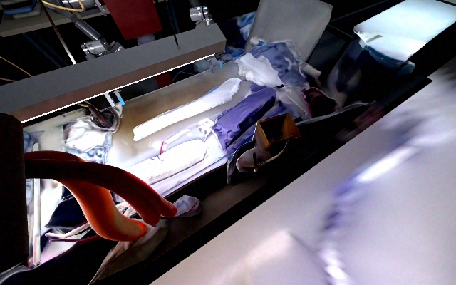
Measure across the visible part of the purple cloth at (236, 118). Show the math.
True size: about 48.6 cm
Edges: (216, 138), (269, 87)
Size in the image = sqrt((269 - 216)^2 + (138 - 87)^2) = 74 px
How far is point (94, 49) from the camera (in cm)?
78.1
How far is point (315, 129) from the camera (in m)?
0.762
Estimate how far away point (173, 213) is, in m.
0.603
